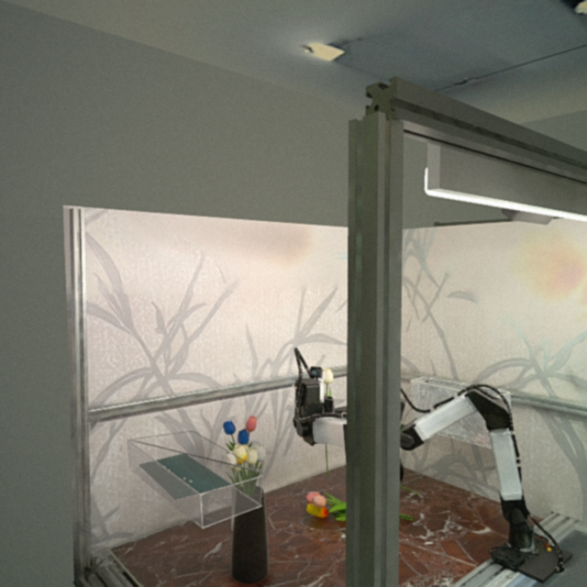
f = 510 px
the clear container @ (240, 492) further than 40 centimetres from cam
Yep.
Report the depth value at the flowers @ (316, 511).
158 centimetres.
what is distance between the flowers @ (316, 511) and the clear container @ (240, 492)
76 centimetres.
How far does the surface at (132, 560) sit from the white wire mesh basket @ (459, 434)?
113 centimetres.
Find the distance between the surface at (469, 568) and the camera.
133 centimetres.
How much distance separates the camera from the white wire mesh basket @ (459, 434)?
181 centimetres.
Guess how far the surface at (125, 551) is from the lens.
140 centimetres.
